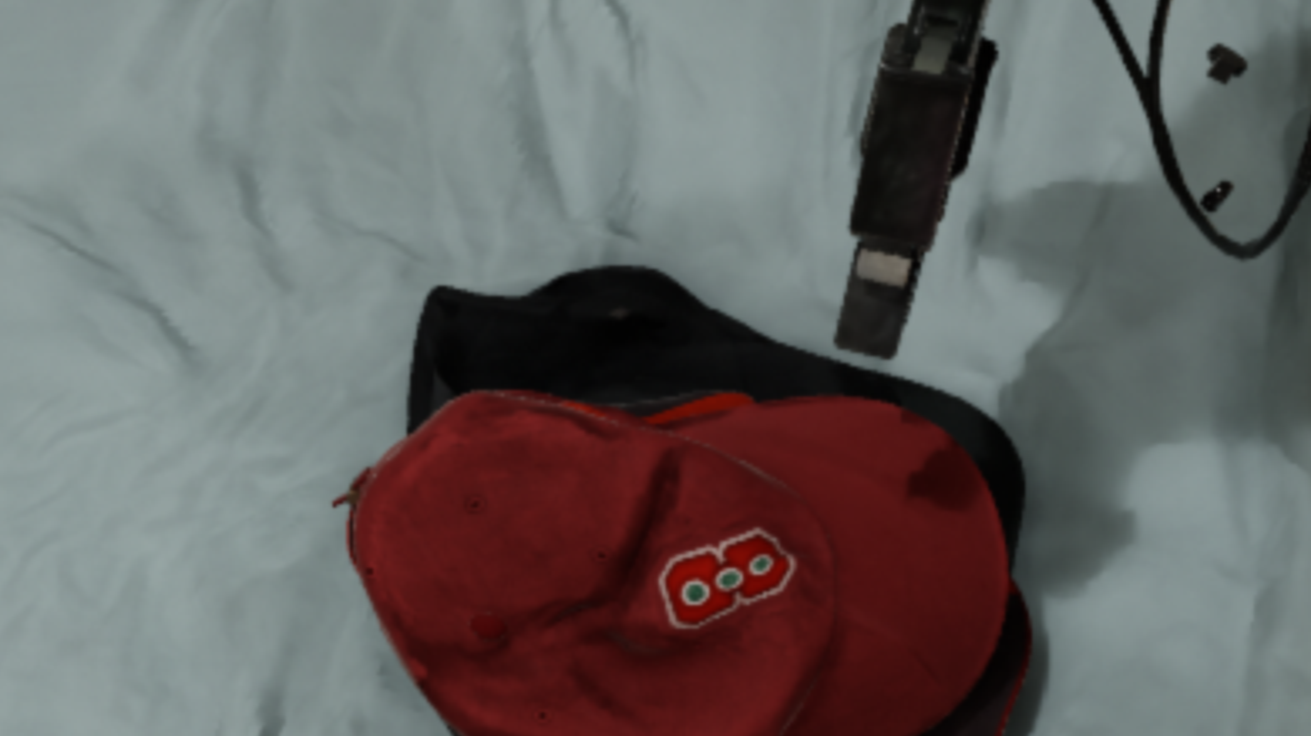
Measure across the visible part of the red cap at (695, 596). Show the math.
Physical size ≈ 24.9 cm
Endpoints: (367, 590), (1004, 603)
Size in pixels = √((1004 - 367)² + (603 - 590)²) = 637 px
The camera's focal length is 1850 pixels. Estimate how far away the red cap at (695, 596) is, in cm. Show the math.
Distance from the camera = focal length × physical size / size in pixels = 1850 × 24.9 / 637 = 72.3 cm
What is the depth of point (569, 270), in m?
0.931
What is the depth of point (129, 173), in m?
1.037
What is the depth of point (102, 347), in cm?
96.2
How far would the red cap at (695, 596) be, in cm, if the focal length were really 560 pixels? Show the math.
Distance from the camera = focal length × physical size / size in pixels = 560 × 24.9 / 637 = 21.9 cm
